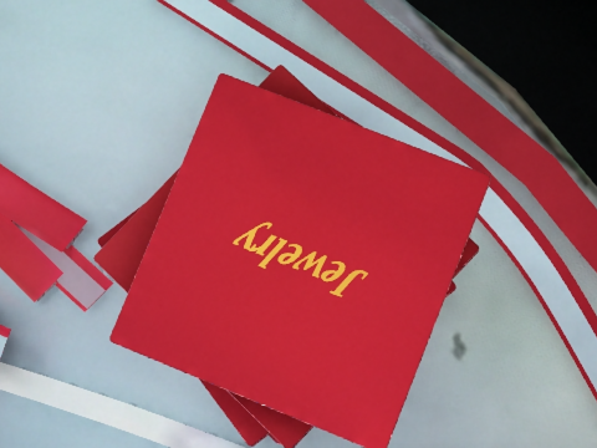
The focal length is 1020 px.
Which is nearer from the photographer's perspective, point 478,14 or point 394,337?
point 394,337

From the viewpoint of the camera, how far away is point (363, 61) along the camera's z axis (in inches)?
15.84

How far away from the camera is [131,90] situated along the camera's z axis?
404mm

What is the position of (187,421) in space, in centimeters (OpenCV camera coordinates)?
(-4.3, 7.6, 38.9)

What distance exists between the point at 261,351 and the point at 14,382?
13.4cm

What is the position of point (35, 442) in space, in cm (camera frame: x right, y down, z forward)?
(-10.1, 8.4, 39.0)

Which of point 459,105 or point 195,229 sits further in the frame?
point 459,105

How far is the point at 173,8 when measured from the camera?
1.330ft

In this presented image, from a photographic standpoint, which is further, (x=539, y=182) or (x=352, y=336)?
(x=539, y=182)

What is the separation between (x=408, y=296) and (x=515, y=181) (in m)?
0.111

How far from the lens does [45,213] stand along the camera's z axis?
1.295ft

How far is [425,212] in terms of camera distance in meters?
0.307

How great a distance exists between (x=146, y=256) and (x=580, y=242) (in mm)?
173

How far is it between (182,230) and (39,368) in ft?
0.394

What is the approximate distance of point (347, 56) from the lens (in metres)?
0.403

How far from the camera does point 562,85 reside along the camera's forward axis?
764mm

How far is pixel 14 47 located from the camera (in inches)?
16.07
